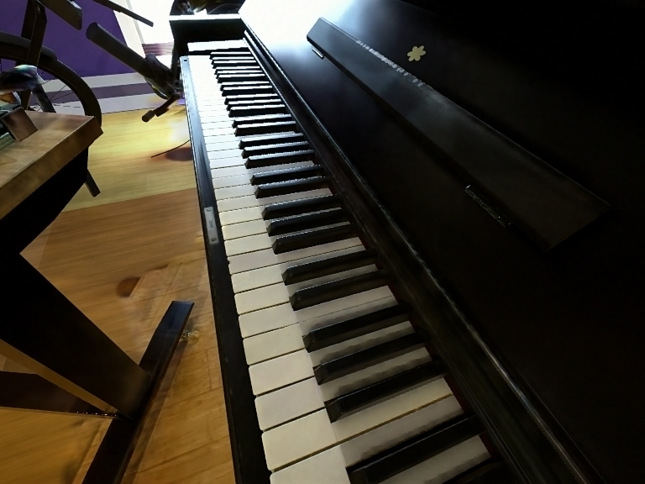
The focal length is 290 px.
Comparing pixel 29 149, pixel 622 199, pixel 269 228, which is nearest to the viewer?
pixel 622 199

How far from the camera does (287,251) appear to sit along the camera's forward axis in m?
0.32

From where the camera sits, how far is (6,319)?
433 millimetres

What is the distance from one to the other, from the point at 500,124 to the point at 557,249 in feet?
0.34

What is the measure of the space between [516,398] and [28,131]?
27.65 inches

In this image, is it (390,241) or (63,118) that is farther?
(63,118)

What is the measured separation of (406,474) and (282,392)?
9.8 centimetres

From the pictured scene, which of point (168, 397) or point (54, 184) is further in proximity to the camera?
point (168, 397)

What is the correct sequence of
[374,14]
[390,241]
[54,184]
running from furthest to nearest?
[54,184]
[374,14]
[390,241]

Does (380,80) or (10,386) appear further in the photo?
(10,386)

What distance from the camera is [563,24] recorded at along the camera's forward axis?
19.1 cm

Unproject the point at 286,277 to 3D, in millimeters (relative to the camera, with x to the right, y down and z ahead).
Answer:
(-35, 35, 285)

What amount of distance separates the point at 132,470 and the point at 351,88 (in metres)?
1.04

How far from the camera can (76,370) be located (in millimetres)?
564

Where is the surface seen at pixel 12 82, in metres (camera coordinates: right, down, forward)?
(-0.485, -0.249, 0.459)

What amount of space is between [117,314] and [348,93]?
115.0 centimetres

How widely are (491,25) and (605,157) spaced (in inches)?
6.15

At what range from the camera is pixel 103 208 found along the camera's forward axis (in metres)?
1.45

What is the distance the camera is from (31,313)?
0.47 meters

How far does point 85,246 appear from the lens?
128.6cm

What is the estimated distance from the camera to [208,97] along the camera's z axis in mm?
573

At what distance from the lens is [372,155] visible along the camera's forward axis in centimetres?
29.5

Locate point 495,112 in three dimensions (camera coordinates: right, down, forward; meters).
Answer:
(0.133, -0.100, 0.227)
